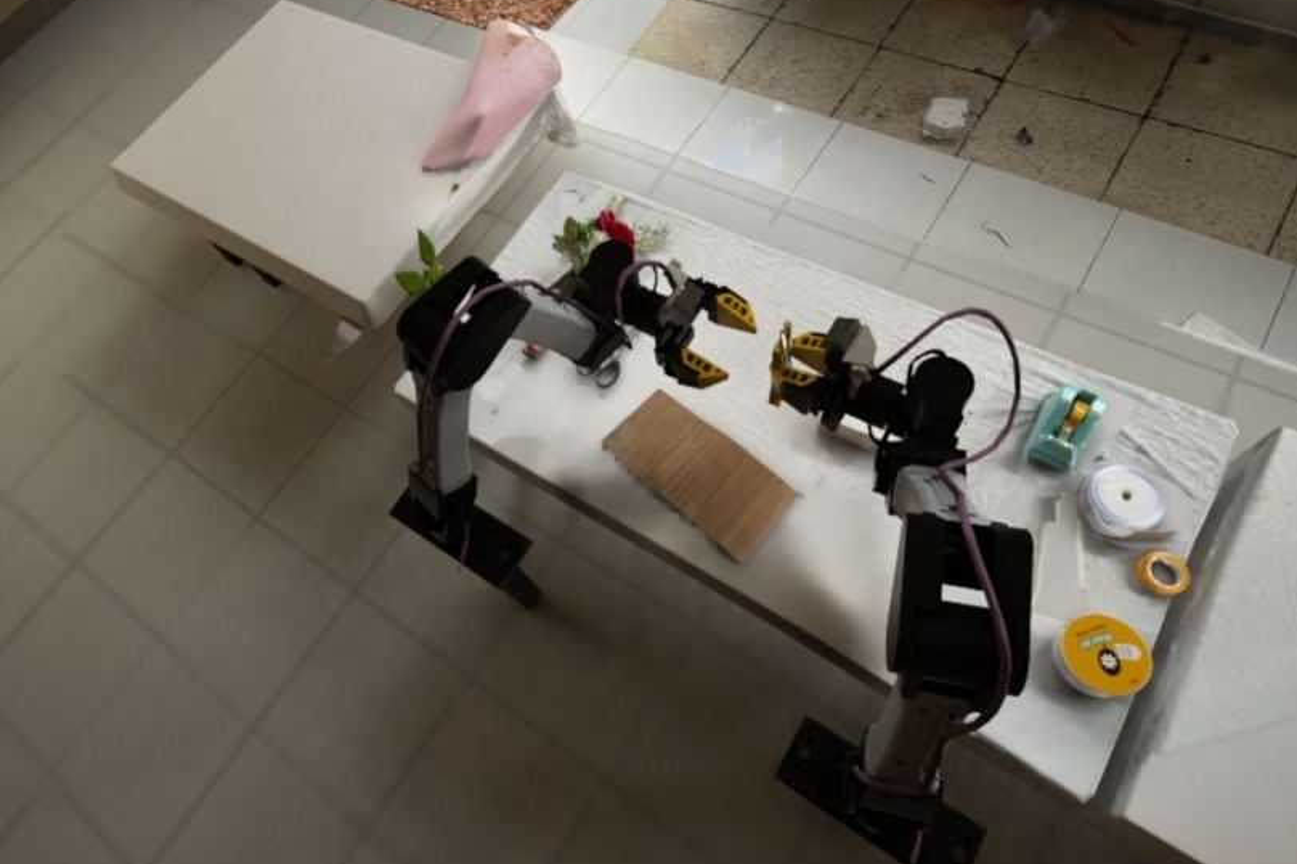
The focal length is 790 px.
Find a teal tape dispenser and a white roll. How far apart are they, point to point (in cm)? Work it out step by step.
Teal tape dispenser: at (1063, 447), depth ≈ 100.2 cm
White roll: at (1121, 489), depth ≈ 97.6 cm
Gap across the image ≈ 7.4 cm
Depth gap = 100.2 - 97.6 = 2.6 cm
Distance = √(gap across the image² + depth gap²) = √(7.4² + 2.6²) = 7.8 cm
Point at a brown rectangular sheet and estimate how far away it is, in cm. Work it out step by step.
Pixel: (707, 477)
Edges: (632, 412), (770, 528)
Apparent size = √((770 - 632)² + (528 - 412)²) = 180 px
Real size ≈ 25.8 cm
Depth = focal length · real size / apparent size = 790 · 25.8 / 180 = 113.2 cm
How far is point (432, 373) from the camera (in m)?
0.82
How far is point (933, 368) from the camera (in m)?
0.79
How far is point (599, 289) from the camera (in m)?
0.97
